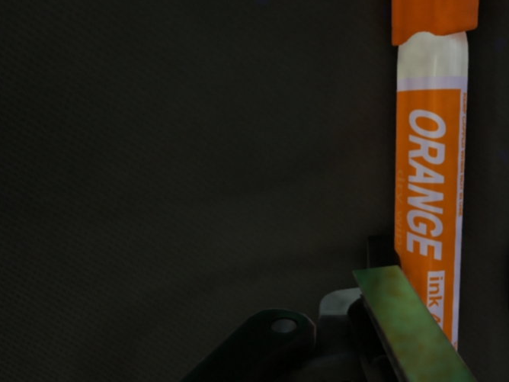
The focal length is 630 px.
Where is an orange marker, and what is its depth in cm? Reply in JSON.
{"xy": [423, 259], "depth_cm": 14.8}
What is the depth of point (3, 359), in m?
0.177
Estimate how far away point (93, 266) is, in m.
0.170
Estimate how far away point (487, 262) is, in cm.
16.6
